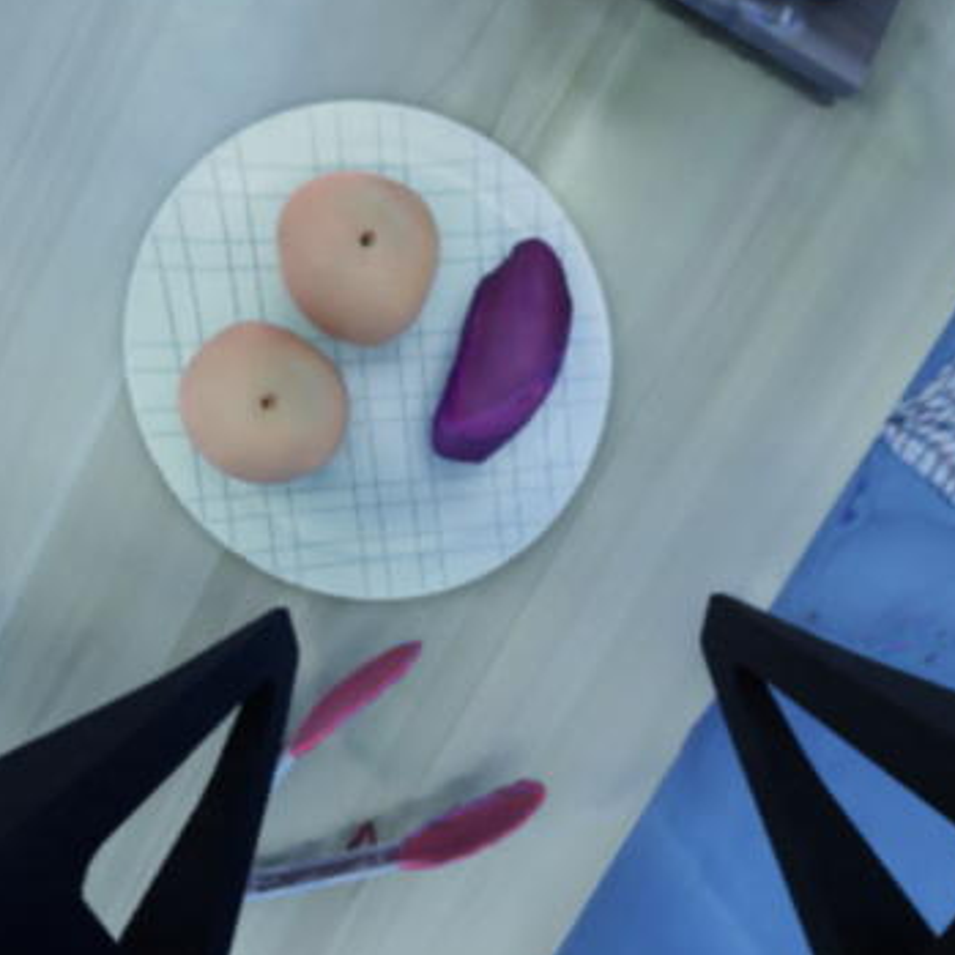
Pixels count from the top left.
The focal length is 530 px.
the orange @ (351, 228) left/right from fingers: left: 5.4 cm
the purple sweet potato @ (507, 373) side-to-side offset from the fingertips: right: 1.3 cm
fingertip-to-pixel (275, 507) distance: 20.7 cm
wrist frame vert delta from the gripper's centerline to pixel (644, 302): up: 3.4 cm
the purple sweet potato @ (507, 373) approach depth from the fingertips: 15.8 cm
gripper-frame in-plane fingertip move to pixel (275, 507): left: 11.1 cm and down: 6.2 cm
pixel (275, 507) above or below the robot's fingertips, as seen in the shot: above
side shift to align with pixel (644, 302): right: 9.6 cm
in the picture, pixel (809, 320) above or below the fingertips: above
